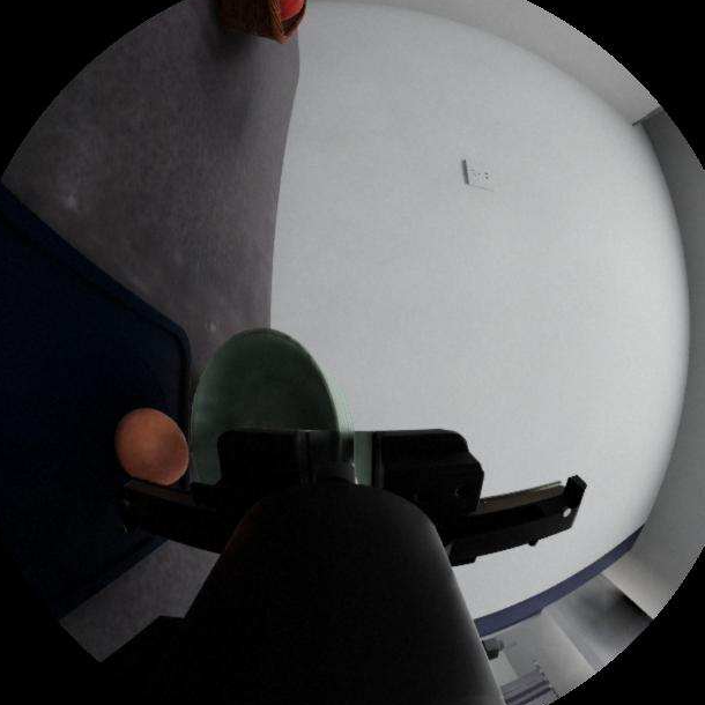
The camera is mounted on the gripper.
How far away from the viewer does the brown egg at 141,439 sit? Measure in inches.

Measured from the camera, the brown egg at 141,439 is 4 inches away.

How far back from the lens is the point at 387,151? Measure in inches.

From where the picture was taken, the point at 387,151 is about 22 inches away.

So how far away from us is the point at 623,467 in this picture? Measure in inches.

Judging by eye, the point at 623,467 is 29 inches from the camera.

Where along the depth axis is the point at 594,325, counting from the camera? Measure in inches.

The distance from the camera to the point at 594,325 is 26 inches.

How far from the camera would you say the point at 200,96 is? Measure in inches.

Measured from the camera, the point at 200,96 is 6 inches away.

